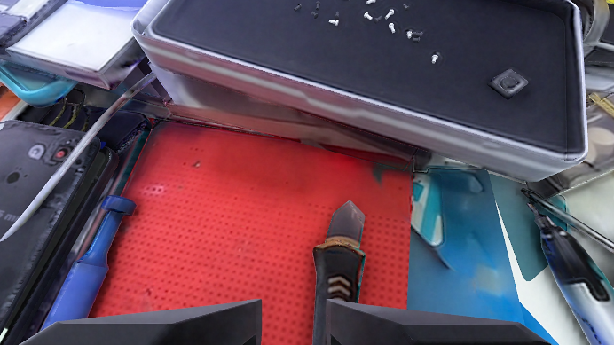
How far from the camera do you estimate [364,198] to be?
0.163m

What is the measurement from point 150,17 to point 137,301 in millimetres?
143

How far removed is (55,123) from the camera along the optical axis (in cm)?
18.4

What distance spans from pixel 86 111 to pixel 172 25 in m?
0.107

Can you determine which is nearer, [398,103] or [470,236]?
[398,103]

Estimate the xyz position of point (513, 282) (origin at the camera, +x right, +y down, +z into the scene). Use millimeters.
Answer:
(102, 54, 145)

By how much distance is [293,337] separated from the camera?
0.135m

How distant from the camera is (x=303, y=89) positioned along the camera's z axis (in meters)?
0.117

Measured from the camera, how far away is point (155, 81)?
17.8 centimetres

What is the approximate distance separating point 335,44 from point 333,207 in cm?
8.6

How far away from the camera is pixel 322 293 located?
0.439 ft

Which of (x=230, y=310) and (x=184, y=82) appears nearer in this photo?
(x=230, y=310)

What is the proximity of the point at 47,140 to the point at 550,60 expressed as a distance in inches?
10.62

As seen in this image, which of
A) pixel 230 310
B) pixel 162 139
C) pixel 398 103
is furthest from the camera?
pixel 162 139

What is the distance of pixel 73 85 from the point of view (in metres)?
0.153

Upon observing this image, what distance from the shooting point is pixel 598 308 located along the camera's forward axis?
12.5cm

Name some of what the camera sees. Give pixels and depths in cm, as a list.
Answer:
- blue screwdriver [90,266]: 13.8 cm
- black phone [71,217]: 14.6 cm

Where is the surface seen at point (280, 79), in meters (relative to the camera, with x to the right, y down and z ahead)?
(-0.011, -0.039, 0.116)
